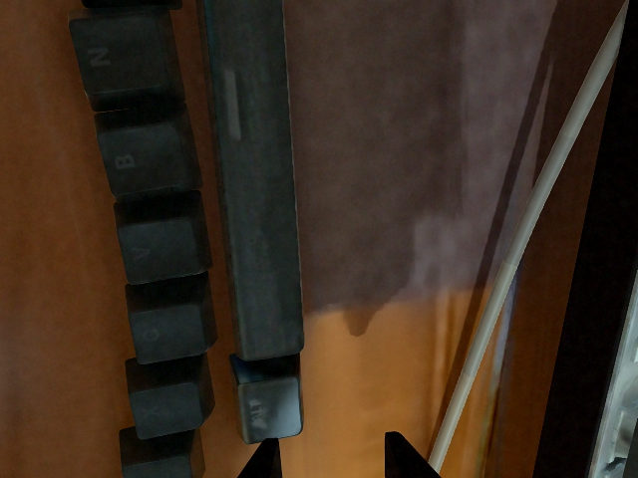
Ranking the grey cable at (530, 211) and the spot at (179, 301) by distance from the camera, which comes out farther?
The grey cable at (530, 211)
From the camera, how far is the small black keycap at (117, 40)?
8.4 cm
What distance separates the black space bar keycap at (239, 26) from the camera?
9.1 cm
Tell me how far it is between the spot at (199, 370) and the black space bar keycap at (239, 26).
7.3 cm
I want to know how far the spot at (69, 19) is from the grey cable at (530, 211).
11.1 cm
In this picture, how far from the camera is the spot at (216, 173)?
10.3 cm
